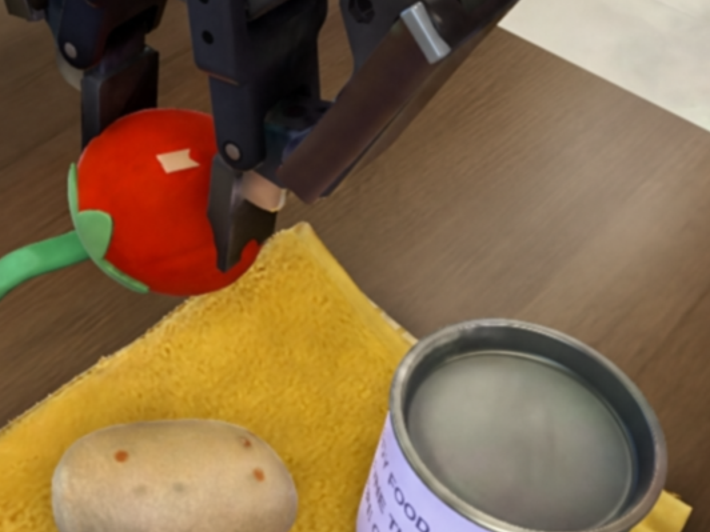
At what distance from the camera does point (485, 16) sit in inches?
7.60

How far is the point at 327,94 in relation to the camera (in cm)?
46.7

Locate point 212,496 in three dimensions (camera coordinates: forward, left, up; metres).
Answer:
(0.249, 0.034, -0.055)

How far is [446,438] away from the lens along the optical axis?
0.258 meters

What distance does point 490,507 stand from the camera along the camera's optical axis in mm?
246

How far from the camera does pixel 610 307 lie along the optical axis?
0.400 m

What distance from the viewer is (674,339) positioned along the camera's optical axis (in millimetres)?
394

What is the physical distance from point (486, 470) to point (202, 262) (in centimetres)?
8.5

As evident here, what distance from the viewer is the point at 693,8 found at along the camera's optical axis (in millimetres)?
2036

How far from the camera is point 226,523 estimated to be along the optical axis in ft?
0.818

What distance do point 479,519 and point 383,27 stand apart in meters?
0.110

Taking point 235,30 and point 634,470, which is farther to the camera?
point 634,470

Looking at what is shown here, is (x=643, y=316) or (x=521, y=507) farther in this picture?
(x=643, y=316)

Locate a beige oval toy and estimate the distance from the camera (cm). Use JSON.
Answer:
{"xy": [118, 479], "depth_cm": 24.5}

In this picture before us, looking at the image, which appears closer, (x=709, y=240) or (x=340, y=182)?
(x=340, y=182)

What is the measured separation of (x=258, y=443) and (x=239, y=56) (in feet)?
0.328

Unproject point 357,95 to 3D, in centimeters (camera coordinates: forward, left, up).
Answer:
(20.0, 0.0, 3.3)

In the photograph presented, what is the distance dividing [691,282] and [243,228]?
0.221 m

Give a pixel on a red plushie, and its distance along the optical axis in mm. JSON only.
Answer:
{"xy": [154, 152], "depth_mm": 253}
